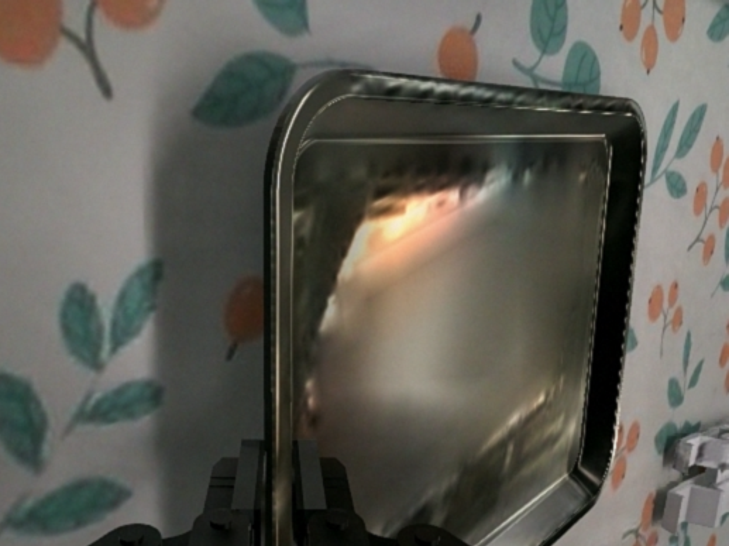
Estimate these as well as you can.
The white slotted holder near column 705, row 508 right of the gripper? yes
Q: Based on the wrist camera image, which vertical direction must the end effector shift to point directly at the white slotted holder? down
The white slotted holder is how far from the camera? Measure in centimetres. 47.9 cm
